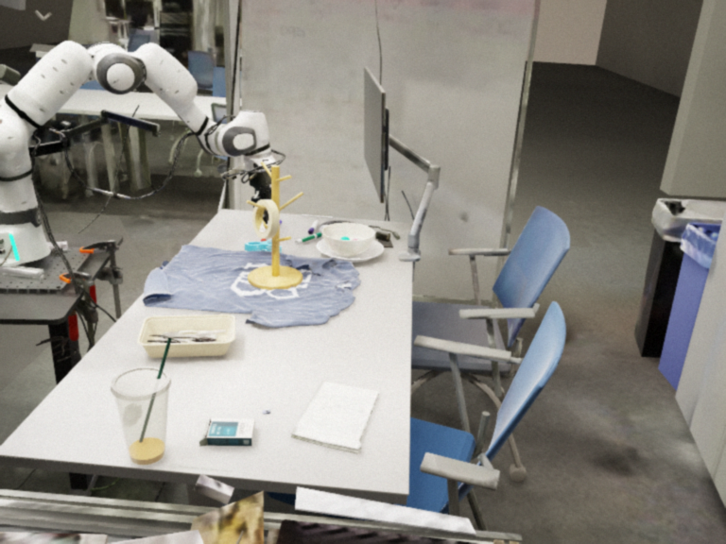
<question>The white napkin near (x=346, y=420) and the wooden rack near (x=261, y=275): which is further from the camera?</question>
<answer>The wooden rack.</answer>
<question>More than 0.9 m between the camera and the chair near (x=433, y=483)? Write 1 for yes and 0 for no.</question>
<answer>1</answer>
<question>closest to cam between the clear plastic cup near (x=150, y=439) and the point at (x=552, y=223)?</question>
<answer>The clear plastic cup near (x=150, y=439).</answer>
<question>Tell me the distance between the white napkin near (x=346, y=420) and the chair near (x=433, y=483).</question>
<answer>0.40 m.</answer>
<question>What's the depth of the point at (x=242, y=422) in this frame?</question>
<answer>1.31 m.</answer>
